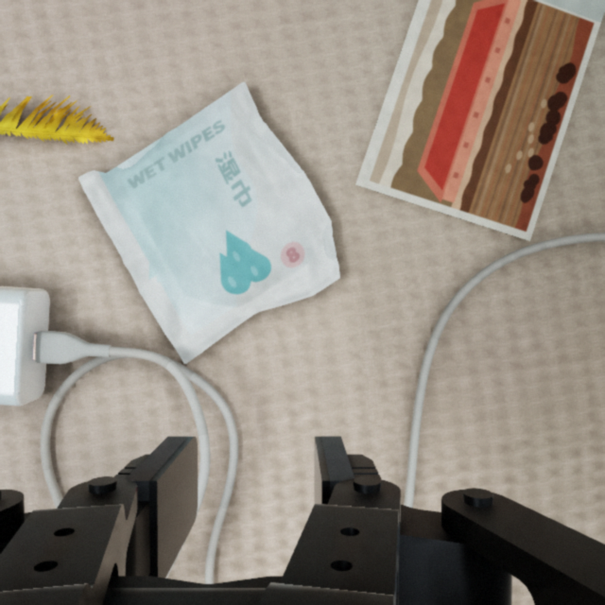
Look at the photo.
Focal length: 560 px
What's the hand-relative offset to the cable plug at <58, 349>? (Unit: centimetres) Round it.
Go 10 centimeters to the left, 2 centimeters up and 11 centimeters forward.
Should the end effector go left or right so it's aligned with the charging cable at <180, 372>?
I'm going with left.
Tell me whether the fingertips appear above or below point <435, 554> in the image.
In the image, the fingertips are above point <435, 554>.
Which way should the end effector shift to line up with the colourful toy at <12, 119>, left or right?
Pretty sure it's left.
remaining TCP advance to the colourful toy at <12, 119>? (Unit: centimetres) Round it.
About 12 centimeters along the axis.
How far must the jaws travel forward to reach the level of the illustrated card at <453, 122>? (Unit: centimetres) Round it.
About 13 centimeters, forward only.
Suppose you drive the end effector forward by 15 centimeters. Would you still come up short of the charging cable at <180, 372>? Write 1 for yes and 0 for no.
0
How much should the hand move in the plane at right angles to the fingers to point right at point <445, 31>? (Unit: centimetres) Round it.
Roughly 8 centimeters to the right and 17 centimeters up.
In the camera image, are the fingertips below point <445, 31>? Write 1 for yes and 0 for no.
1.
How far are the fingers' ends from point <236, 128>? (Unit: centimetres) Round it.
I'd put it at 17 centimeters.
